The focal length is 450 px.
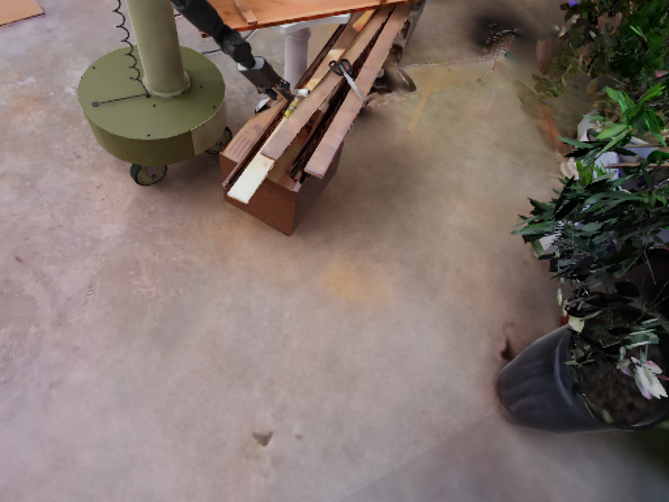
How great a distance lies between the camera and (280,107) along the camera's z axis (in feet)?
5.54

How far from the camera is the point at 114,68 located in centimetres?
191.4

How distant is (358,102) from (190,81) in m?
0.82

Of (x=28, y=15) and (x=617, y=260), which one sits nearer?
(x=617, y=260)

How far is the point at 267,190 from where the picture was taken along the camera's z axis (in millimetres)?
1634

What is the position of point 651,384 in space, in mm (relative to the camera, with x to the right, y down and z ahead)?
(984, 416, 1400)

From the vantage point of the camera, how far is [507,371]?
177.8cm

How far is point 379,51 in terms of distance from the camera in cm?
173.1

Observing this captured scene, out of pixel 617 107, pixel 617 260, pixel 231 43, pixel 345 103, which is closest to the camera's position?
pixel 231 43

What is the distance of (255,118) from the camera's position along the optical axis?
1.70 metres

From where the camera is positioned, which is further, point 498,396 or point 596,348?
point 498,396

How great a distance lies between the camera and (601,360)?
130.7cm

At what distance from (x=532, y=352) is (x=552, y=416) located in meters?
0.23

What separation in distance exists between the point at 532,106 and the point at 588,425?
5.832 feet

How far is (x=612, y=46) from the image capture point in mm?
2165

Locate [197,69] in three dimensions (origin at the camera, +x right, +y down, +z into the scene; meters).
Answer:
(-0.601, -0.797, 1.984)

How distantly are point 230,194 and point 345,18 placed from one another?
878mm

